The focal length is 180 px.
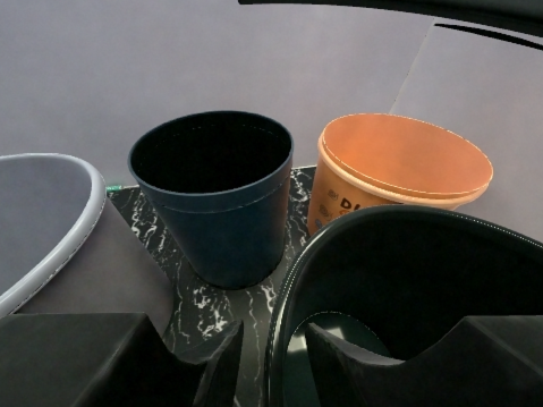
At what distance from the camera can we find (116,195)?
54.5 cm

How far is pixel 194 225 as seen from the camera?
8.48 inches

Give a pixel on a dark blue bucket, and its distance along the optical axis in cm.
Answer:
(202,201), 18.5 cm

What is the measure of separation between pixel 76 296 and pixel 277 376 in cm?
18.4

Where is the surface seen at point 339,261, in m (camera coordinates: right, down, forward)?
(0.077, 0.067, 0.211)

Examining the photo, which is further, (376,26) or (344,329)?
(376,26)

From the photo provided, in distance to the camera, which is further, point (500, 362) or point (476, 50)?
point (476, 50)

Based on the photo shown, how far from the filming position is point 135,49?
14.42 inches

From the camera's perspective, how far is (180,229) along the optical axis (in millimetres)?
232

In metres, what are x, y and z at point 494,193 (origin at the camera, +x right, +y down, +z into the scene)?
(0.432, -0.019, 0.368)

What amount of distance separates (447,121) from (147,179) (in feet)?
2.033

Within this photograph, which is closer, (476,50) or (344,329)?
(344,329)

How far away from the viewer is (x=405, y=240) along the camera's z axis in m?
0.192

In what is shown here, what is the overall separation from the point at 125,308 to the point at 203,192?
0.269m

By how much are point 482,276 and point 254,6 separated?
1.790 ft

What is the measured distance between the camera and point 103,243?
176 mm

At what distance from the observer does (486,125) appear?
0.361 m

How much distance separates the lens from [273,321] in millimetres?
102
